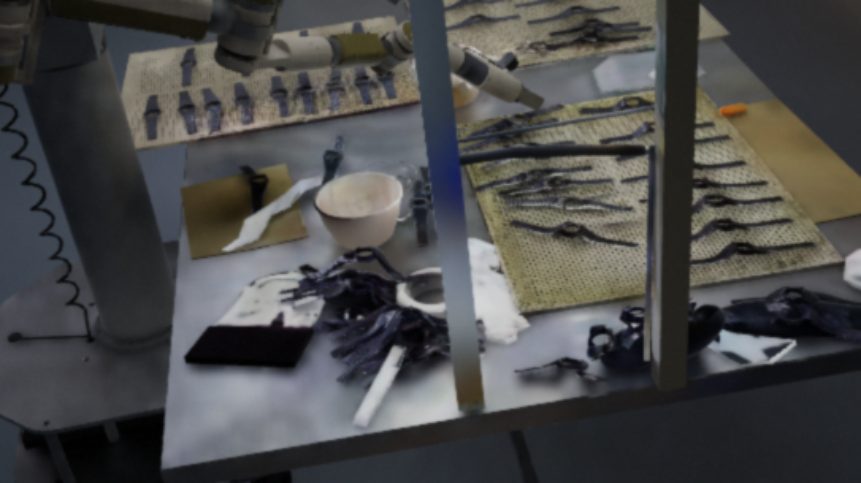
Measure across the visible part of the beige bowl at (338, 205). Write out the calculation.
Actual size ≈ 13.2 cm
Edge pixels: (317, 211), (399, 211)
Size in the image = 399 − 317 = 82 px
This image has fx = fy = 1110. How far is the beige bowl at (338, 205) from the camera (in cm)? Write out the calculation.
Depth = focal length × actual size ÷ size in the image = 1110 × 13.2 ÷ 82 = 178.7 cm
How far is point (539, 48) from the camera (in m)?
2.336
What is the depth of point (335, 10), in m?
2.710
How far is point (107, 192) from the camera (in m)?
1.977
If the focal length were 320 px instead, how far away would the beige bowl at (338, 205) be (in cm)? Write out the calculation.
Depth = focal length × actual size ÷ size in the image = 320 × 13.2 ÷ 82 = 51.5 cm
